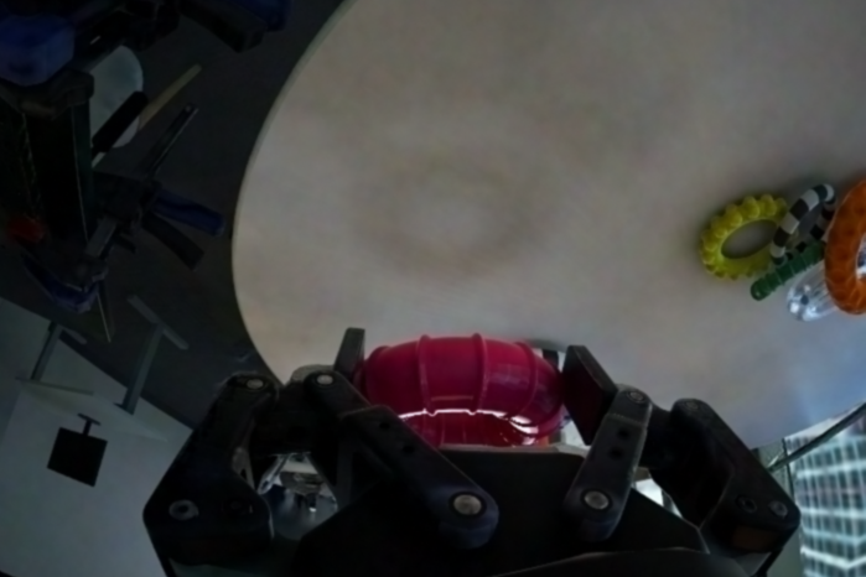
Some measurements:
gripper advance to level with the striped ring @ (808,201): 16 millimeters
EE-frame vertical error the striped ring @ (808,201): up 69 millimeters
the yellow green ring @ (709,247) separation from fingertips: 162 millimeters
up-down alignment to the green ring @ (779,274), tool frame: up 23 millimeters
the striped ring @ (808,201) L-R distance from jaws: right 189 millimeters
